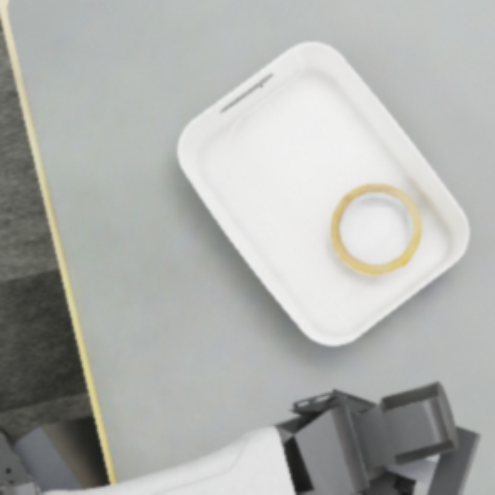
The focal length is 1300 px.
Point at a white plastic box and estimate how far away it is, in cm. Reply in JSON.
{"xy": [303, 146], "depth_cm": 140.1}
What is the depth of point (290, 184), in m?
1.396
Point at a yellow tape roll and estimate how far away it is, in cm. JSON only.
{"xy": [365, 270], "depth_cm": 134.7}
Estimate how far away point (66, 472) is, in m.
1.356
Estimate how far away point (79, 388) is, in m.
2.137
